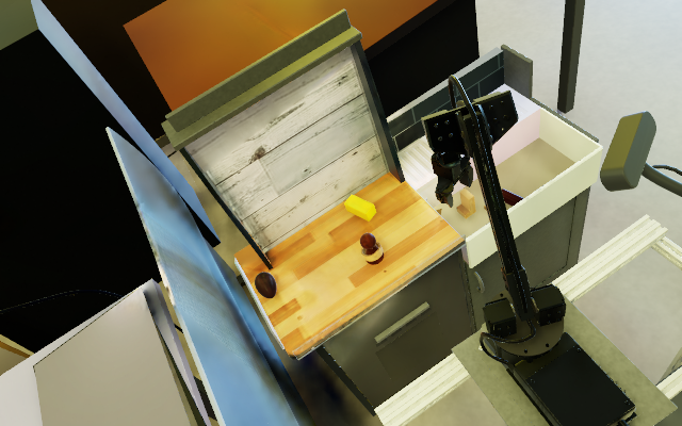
Prompt: Depth comparison between the spot at column 116, row 325 and the yellow block @ column 356, row 208: which is farther? Tell me briefly.
Response: That's the yellow block @ column 356, row 208.

Prompt: What distance separates the yellow block @ column 356, row 208 from the dark brown egg @ column 261, row 282? (Unit: centimeters) Tell me briefly.
Response: Approximately 24.4cm.

Prompt: I'd like the distance from the camera to the spot at column 261, row 263. (Unit: centimeters) Tell me briefly.
Response: Roughly 105.9cm.

Prompt: Judge whether the dark brown egg @ column 261, row 282 lies more than 40cm away from the camera. Answer yes or no.
Response: Yes

Prompt: Camera-to-spot at column 470, row 372 range? (Unit: centimeters) Tell me briefly.
Response: Around 74.4cm.

